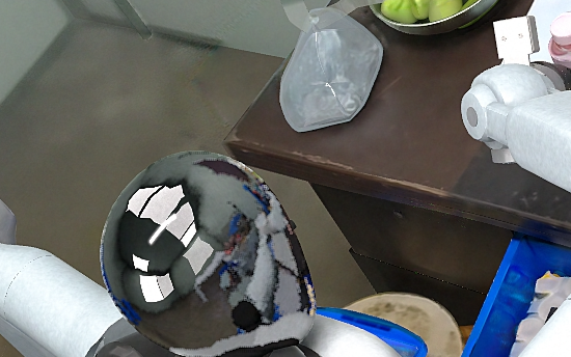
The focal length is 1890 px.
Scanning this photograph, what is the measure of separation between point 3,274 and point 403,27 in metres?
0.856

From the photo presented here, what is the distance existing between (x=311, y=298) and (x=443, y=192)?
820mm

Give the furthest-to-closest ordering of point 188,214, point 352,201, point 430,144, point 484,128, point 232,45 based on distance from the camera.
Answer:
point 232,45 → point 352,201 → point 430,144 → point 484,128 → point 188,214

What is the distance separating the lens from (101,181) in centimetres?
404.1

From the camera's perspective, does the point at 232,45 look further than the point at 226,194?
Yes

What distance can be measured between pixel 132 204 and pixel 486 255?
44.11 inches

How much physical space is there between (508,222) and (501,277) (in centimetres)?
7.3

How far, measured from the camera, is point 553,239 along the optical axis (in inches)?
95.53

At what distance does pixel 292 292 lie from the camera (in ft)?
5.488

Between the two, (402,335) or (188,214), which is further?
(402,335)

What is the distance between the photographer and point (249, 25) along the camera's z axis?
4.007 m

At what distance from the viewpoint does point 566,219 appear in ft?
7.823

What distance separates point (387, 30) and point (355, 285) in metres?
0.852

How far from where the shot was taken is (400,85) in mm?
2684

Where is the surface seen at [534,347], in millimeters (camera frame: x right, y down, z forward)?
(223, 151, 1695)

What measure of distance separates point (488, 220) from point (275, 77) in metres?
0.474

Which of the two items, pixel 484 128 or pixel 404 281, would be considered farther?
pixel 404 281

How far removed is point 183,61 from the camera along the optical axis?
4.185 m

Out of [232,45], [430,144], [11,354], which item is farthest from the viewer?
[232,45]

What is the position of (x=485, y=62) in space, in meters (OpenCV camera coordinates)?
(0.279, -0.161, 2.637)

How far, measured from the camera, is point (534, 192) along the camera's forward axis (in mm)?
2438

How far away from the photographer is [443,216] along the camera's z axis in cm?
261.5

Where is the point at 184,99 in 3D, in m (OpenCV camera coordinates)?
(-0.219, -0.172, 4.098)
